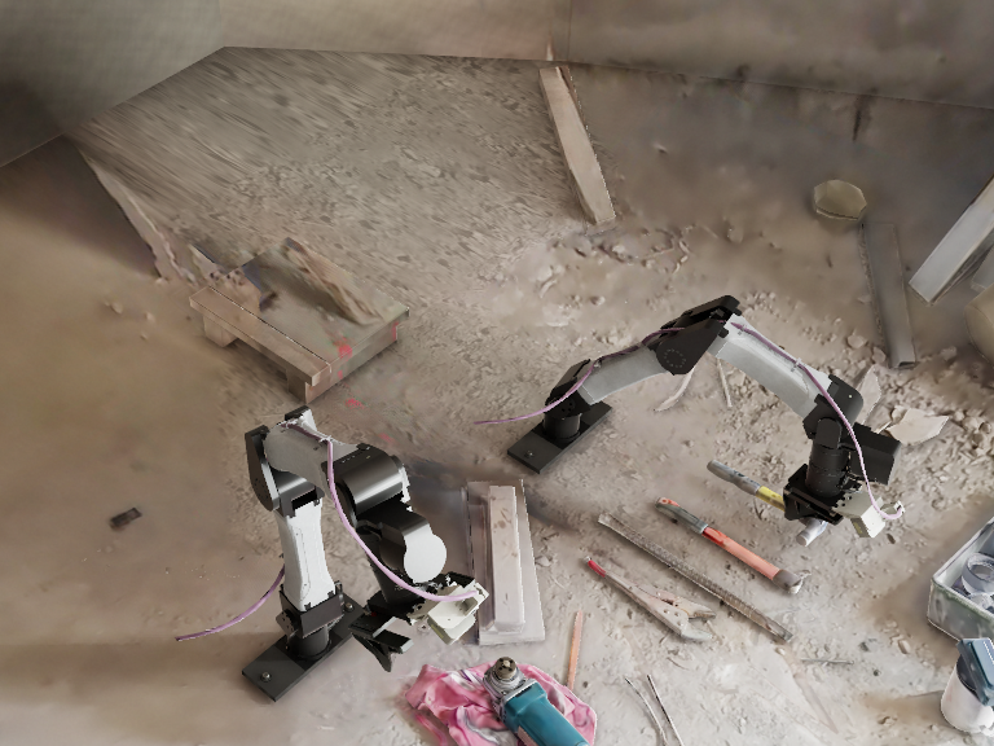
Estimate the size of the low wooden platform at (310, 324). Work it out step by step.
Actual size ≈ 32.1 cm
Opposite edges: (231, 271), (365, 361)
Size in the image = sqrt((365 - 231)^2 + (361 - 271)^2) = 161 px
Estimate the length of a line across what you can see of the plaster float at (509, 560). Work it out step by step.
Actual size ≈ 9.8 cm
Opposite edges: (472, 563), (532, 559)
Size in the image = sqrt((532 - 472)^2 + (563 - 559)^2) = 60 px
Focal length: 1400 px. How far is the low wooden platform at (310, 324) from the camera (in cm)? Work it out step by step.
Depth = focal length * actual size / size in the image = 1400 * 32.1 / 161 = 279.1 cm
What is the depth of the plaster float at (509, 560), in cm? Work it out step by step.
Depth = focal length * actual size / size in the image = 1400 * 9.8 / 60 = 228.7 cm
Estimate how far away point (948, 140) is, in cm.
314.8
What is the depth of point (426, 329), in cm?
269.7
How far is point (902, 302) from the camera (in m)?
2.732
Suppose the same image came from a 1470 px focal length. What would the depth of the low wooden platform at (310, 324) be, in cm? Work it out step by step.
Depth = focal length * actual size / size in the image = 1470 * 32.1 / 161 = 293.1 cm
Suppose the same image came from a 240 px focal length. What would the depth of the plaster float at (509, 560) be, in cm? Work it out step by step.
Depth = focal length * actual size / size in the image = 240 * 9.8 / 60 = 39.2 cm
